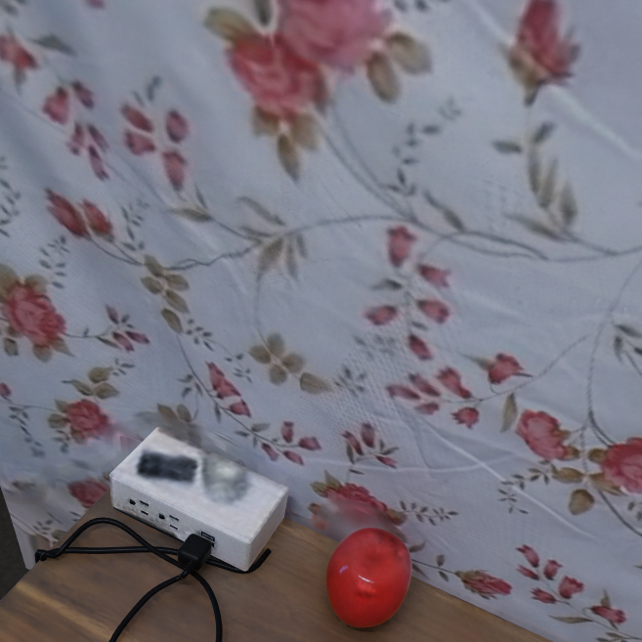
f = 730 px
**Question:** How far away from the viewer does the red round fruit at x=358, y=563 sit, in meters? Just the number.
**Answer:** 0.560

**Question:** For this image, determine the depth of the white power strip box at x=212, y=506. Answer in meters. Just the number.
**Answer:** 0.615

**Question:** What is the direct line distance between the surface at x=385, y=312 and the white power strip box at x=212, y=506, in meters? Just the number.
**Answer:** 0.246

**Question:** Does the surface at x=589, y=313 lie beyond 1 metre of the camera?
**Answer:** No

